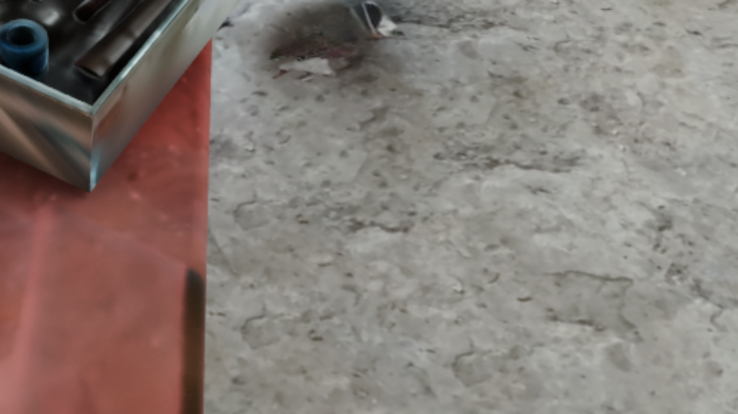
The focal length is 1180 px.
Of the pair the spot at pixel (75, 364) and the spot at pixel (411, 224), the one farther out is the spot at pixel (411, 224).
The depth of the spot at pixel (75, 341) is 41.0 cm.
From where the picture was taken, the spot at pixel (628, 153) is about 143.8 cm away.
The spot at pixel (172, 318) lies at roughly 42.4 cm from the camera.
